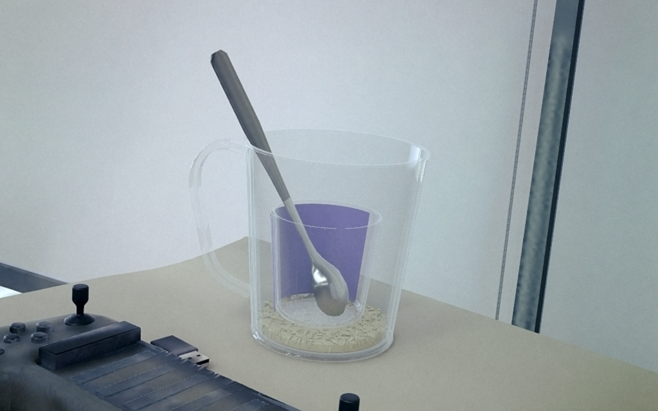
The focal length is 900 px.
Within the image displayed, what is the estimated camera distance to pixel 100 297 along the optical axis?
578mm

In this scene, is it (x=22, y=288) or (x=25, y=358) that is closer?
(x=25, y=358)

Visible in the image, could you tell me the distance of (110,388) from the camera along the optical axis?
0.39 m

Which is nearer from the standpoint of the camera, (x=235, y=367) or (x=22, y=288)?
(x=235, y=367)

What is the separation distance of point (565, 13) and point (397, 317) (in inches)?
11.45

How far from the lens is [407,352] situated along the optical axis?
0.53 metres

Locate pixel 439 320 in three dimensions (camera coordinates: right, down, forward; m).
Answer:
(0.072, 0.075, 0.587)

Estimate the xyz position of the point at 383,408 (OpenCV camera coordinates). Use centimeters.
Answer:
(2.8, 10.4, 46.1)

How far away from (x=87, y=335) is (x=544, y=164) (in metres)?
0.44

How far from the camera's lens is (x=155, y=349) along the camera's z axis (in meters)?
0.43

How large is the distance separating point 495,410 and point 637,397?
3.50 inches

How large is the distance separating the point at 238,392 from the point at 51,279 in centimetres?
75.2

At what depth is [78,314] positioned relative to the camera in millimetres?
445

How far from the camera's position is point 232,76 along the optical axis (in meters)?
0.50

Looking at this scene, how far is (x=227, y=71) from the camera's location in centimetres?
49.9

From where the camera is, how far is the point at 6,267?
112.3cm

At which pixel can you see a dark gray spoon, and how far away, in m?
(254, 130), 0.507 m

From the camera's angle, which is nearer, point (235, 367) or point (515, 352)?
point (235, 367)
